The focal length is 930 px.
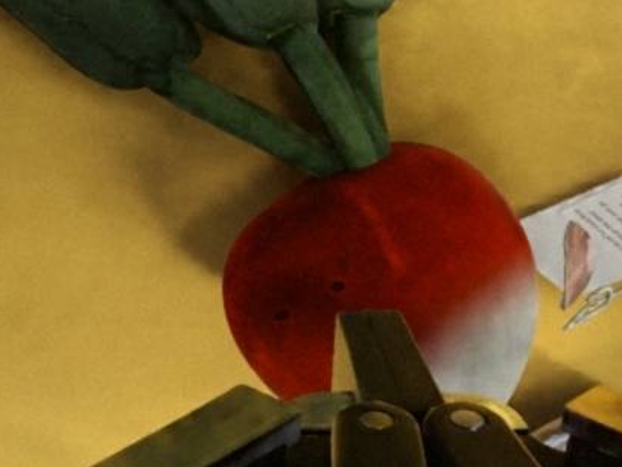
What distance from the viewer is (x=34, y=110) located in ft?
0.822

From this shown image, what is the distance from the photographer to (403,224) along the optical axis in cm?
20.2

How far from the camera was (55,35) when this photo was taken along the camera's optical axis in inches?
8.60

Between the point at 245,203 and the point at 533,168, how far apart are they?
79mm

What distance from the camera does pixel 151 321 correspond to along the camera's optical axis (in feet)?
0.978

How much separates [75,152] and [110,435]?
0.126m

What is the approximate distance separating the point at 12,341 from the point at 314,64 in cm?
16.3

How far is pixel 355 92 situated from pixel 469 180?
34mm

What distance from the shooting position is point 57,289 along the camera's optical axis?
29.2 centimetres

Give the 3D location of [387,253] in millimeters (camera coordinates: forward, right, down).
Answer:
(199, 16, 4)

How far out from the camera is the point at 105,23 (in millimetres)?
214

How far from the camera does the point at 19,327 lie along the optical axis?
1.001 feet

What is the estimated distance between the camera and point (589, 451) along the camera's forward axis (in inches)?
4.80

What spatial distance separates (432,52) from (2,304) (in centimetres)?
16.2

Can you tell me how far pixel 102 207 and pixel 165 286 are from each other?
3.4cm

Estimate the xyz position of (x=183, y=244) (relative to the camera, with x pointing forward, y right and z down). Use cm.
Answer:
(27.6, -3.8, 0.3)

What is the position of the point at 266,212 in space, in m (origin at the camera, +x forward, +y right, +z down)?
(0.223, -0.011, -0.005)

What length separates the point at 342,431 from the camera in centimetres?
12.2
